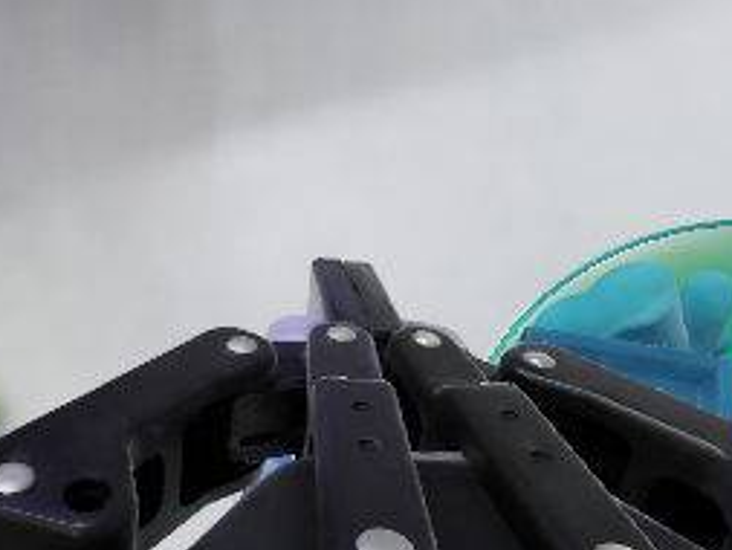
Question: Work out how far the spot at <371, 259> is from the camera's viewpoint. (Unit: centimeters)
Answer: 29.9

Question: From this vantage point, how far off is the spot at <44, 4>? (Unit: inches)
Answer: 11.4

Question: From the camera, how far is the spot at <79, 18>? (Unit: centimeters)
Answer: 29.1

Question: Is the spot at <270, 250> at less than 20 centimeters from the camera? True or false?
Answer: False

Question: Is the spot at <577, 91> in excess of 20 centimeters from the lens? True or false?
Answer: True

